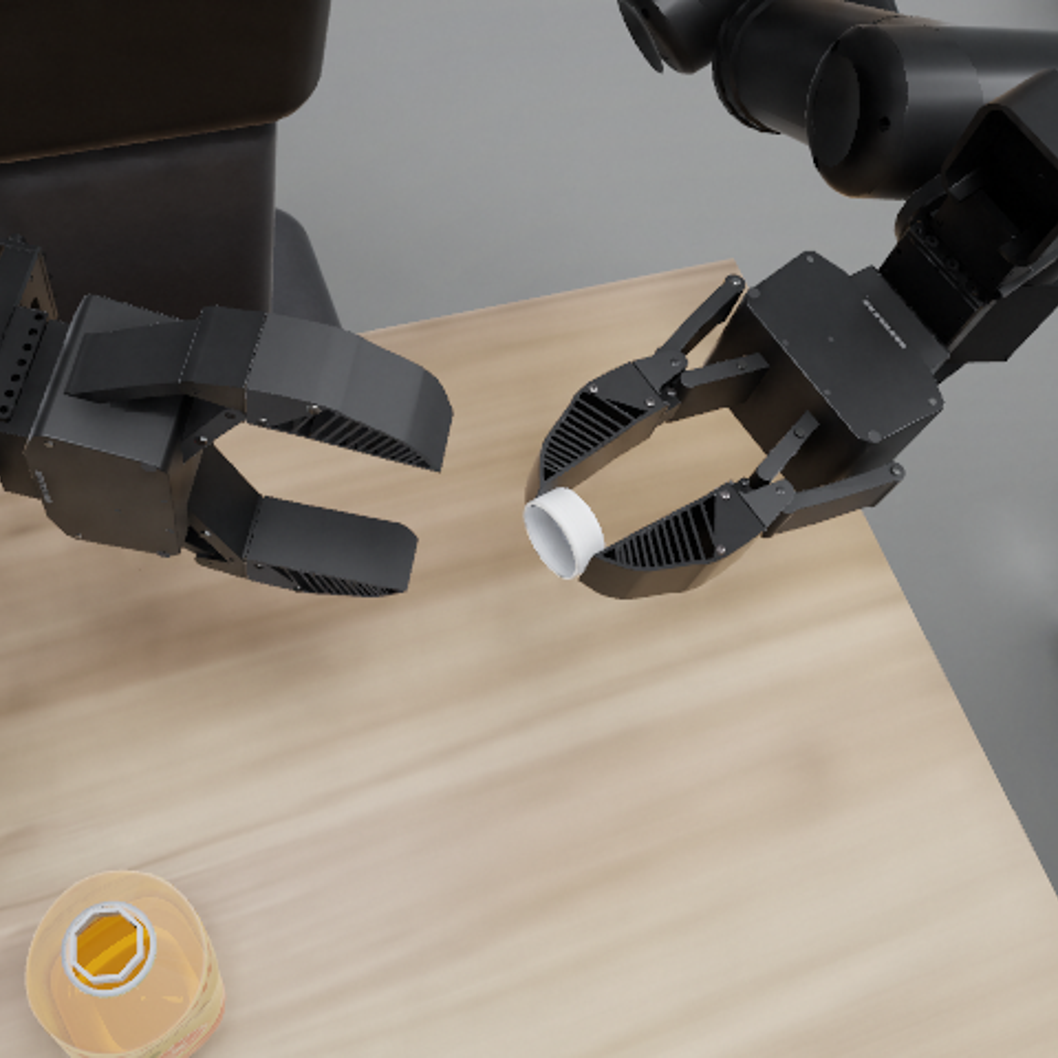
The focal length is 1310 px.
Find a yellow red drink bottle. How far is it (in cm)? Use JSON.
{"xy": [133, 990], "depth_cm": 47.0}
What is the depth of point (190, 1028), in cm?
53.7
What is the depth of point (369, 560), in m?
0.495
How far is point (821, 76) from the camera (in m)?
0.601
